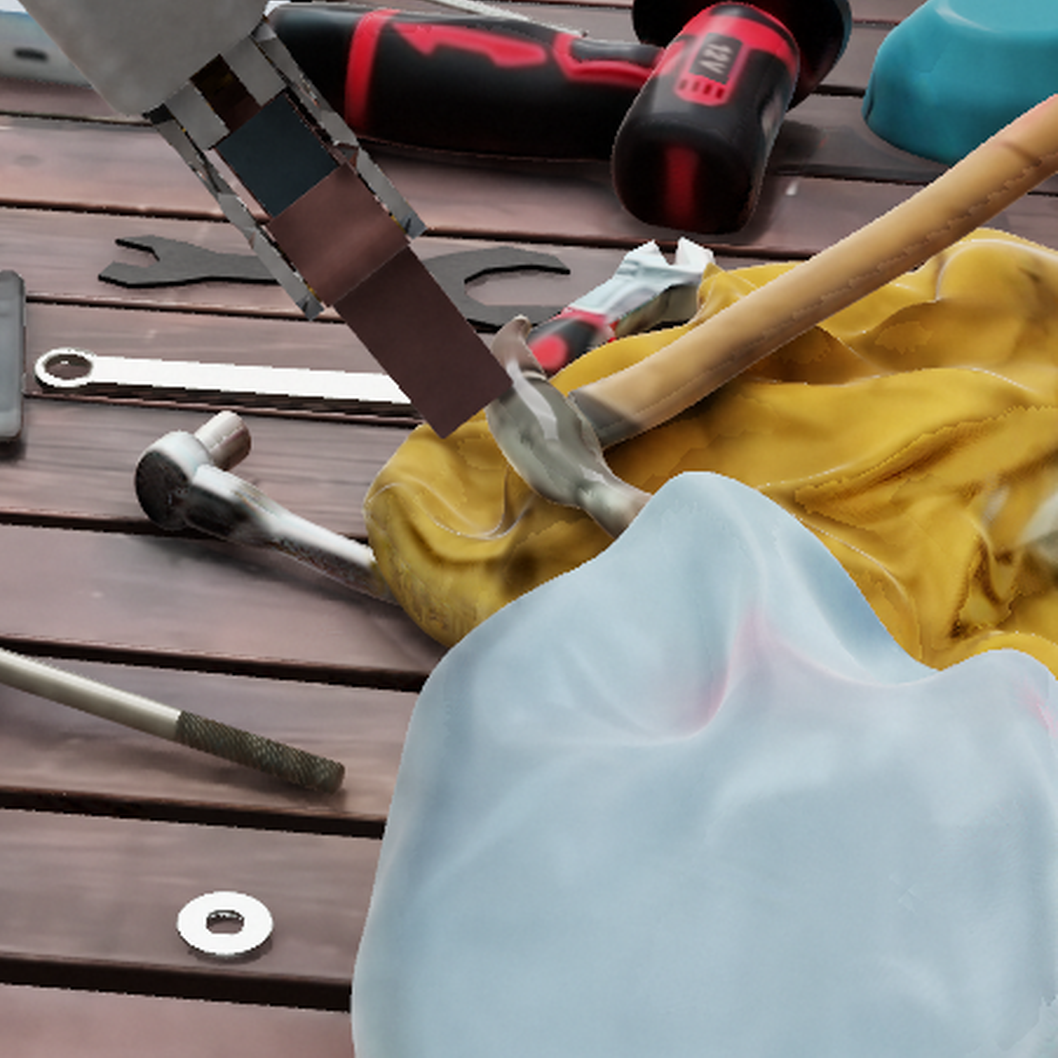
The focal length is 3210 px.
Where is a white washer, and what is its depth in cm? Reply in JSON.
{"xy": [198, 909], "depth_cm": 83.9}
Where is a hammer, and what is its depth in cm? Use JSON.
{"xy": [1016, 160], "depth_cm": 99.0}
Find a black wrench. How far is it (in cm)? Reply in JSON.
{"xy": [174, 268], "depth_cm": 113.9}
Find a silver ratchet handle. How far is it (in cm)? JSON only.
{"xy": [191, 479], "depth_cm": 98.1}
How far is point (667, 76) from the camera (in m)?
1.179
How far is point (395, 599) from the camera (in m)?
0.960
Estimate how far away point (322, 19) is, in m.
1.219
